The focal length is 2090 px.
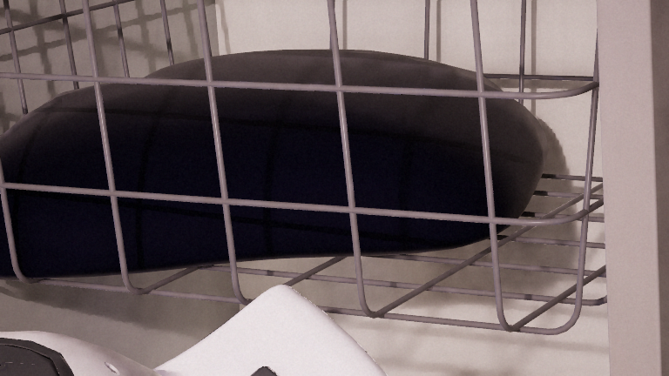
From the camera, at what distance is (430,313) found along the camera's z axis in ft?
3.603

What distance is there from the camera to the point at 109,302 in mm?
1051

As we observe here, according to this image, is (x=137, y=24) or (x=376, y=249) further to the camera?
(x=137, y=24)

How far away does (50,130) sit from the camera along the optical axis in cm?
88.1

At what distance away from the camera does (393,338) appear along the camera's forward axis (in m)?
1.113

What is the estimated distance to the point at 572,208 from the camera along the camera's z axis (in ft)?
3.423

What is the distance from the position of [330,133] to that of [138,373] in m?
0.285

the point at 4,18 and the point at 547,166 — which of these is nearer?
the point at 4,18

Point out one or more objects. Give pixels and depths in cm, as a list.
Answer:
- wire basket (205, 33): 75.5 cm

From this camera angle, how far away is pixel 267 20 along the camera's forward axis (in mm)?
1108

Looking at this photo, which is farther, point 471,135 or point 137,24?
point 137,24

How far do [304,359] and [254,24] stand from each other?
0.447 metres

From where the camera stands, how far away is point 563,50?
40.42 inches

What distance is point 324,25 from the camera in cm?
109.1

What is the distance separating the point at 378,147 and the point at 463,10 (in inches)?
8.33

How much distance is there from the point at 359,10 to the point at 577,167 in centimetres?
14.2

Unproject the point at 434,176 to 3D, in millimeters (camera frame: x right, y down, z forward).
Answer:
(40, -5, 848)

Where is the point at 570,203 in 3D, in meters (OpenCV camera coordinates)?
(0.104, 0.007, 0.921)
